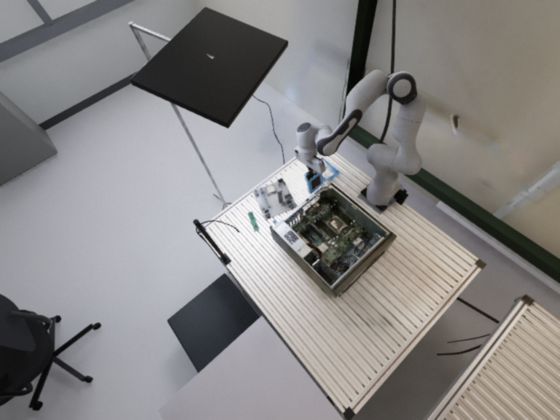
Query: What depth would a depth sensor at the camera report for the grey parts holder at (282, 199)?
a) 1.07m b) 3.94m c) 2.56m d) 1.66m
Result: d
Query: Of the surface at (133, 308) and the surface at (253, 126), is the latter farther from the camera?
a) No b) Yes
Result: b
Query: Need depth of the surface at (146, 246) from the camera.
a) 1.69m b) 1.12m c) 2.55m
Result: c
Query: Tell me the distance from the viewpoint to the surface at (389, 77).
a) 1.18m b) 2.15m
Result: a
